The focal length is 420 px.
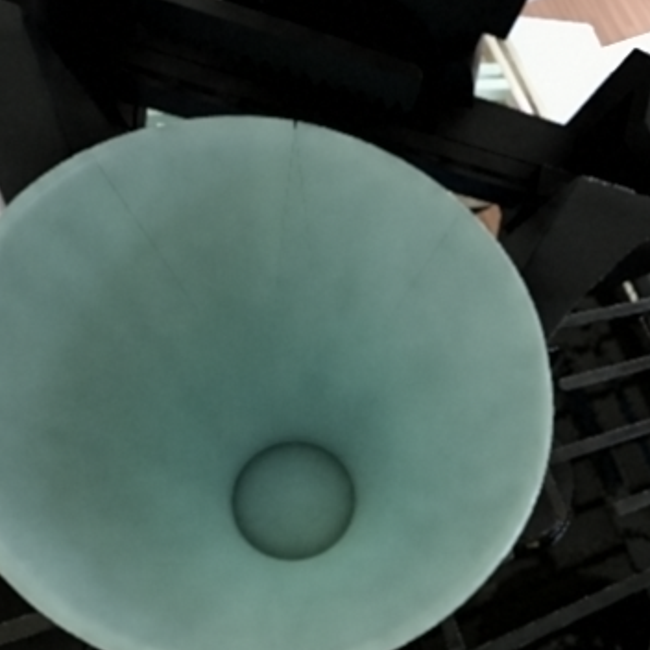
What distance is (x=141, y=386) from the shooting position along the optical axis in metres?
0.11

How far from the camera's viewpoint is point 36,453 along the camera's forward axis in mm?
69

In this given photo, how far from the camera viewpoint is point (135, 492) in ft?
0.30

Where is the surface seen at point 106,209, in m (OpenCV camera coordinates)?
(-0.035, -0.013, 0.089)

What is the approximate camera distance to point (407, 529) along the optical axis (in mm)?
91

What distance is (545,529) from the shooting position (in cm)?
26.4

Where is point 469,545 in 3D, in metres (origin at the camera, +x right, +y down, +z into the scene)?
(0.023, 0.037, 0.056)

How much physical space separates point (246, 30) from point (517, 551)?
33.4 cm

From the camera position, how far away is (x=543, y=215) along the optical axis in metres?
0.10

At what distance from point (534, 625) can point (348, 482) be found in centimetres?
17.0

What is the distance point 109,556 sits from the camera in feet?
0.21

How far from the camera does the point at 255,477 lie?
0.556ft

